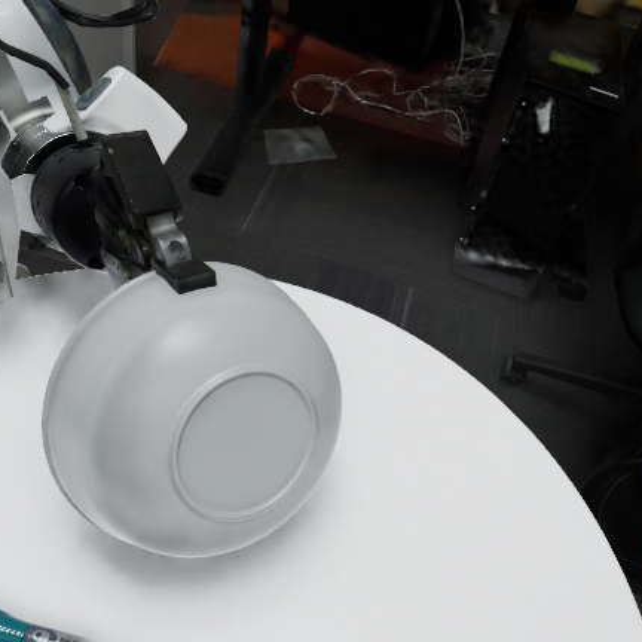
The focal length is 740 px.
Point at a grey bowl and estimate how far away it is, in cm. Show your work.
Position in the image: (173, 440)
Opposite edges: (86, 518), (298, 306)
Size in the image = sqrt((298 - 86)**2 + (518 - 306)**2) = 300 px
Actual size ~ 15.5 cm
Depth = focal length * actual size / size in the image = 740 * 15.5 / 300 = 38.2 cm
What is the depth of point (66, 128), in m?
0.491
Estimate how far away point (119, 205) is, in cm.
42.6
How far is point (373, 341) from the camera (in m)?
0.599
